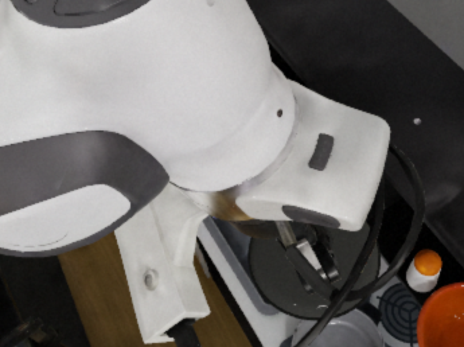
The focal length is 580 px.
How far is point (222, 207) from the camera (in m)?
0.324
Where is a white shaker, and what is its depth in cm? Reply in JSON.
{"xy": [424, 281], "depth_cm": 63.0}
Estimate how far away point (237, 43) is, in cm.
24.1
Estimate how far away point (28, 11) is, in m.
0.208
